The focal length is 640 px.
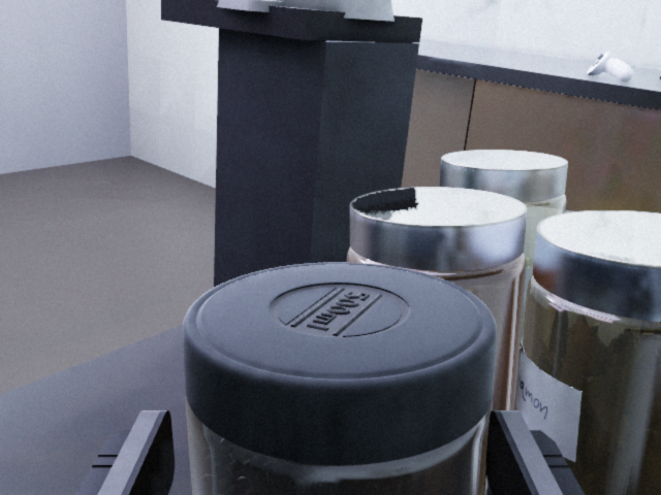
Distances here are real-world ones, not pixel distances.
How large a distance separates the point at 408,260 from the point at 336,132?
0.344 meters

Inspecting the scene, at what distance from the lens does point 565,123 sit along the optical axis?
141.8 cm

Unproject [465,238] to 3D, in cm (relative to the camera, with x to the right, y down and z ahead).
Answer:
(5.3, -0.3, 24.9)

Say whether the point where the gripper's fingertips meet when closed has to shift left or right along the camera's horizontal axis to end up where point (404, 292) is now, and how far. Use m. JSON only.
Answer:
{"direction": "right", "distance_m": 0.023}

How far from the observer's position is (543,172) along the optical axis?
369 mm

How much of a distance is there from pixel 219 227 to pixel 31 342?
52.89 inches

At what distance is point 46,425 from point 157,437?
20.0cm

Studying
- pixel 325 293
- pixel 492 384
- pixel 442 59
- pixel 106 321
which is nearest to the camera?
pixel 492 384

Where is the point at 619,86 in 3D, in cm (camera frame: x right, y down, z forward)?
(59.8, -33.5, 132.3)

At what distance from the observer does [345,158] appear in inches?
23.68

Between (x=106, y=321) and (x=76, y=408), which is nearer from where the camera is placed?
(x=76, y=408)

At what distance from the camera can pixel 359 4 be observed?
22.12 inches

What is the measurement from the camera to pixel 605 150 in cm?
137.4

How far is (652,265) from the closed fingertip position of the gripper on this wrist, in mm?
112

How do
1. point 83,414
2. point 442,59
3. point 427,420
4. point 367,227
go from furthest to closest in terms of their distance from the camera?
point 442,59, point 83,414, point 367,227, point 427,420

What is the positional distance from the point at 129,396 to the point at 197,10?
0.404 meters

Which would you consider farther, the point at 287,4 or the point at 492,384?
the point at 287,4

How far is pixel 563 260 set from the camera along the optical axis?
0.724 ft

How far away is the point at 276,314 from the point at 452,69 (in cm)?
149.1

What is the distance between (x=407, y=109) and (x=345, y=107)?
10.1 centimetres

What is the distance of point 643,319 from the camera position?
20.5cm

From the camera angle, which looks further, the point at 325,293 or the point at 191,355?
the point at 325,293

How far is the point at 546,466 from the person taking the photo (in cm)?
14.4

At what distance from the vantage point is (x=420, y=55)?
161.6cm

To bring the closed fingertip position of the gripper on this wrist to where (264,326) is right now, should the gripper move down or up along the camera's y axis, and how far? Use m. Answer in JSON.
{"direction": "up", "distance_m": 0.029}

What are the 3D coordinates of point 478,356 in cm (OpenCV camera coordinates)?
(3.7, 2.7, 15.8)

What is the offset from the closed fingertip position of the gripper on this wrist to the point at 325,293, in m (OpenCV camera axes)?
(-0.001, -0.036, 0.018)
